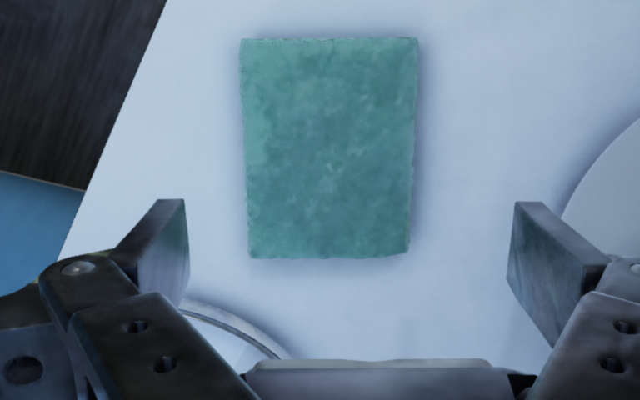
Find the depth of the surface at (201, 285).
22.9 cm

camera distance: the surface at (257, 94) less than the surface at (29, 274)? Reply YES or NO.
YES

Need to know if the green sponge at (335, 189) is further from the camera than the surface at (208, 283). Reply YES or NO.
NO

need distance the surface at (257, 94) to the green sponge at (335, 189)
4.3 cm

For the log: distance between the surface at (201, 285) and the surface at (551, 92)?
15.9 cm

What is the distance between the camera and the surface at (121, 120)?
20.6 cm

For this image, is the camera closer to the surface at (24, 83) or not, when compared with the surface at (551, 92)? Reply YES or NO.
NO

